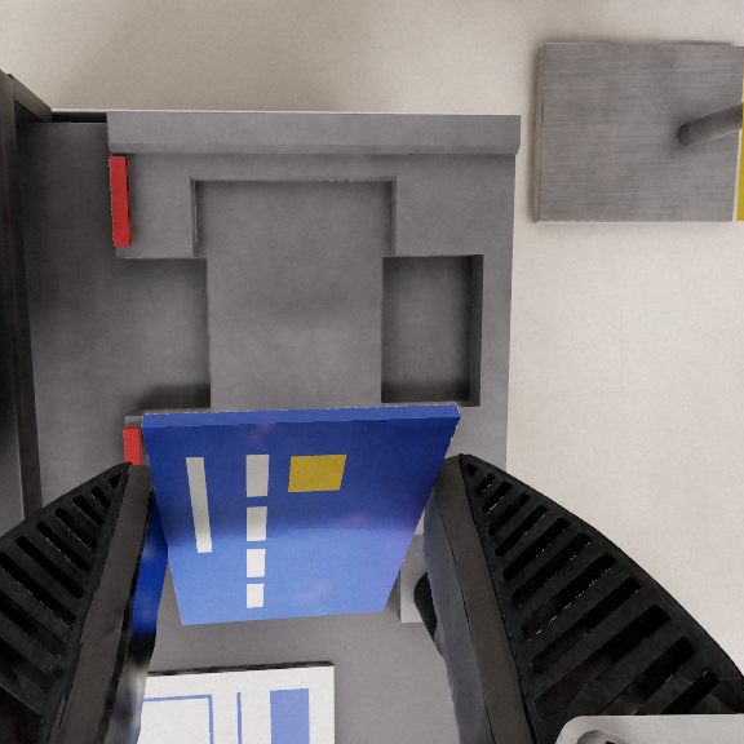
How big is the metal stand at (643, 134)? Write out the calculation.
Physical size ≈ 11.1 cm
Endpoints: (534, 132), (738, 136)
Apparent size = sqrt((738 - 534)^2 + (136 - 132)^2) = 204 px
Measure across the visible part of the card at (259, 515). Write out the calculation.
Physical size ≈ 5.4 cm
Endpoints: (160, 519), (423, 511)
Apparent size = sqrt((423 - 160)^2 + (519 - 511)^2) = 263 px
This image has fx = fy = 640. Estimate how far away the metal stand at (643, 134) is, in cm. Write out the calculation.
Depth = focal length * physical size / apparent size = 640 * 11.1 / 204 = 34.8 cm
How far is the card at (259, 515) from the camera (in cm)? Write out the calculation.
Depth = focal length * physical size / apparent size = 640 * 5.4 / 263 = 13.1 cm
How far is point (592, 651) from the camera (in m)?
0.095
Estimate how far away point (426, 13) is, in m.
0.327
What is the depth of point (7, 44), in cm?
31.2
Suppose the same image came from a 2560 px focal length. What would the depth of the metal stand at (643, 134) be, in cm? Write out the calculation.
Depth = focal length * physical size / apparent size = 2560 * 11.1 / 204 = 139.3 cm
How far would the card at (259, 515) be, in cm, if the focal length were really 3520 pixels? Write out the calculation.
Depth = focal length * physical size / apparent size = 3520 * 5.4 / 263 = 72.3 cm
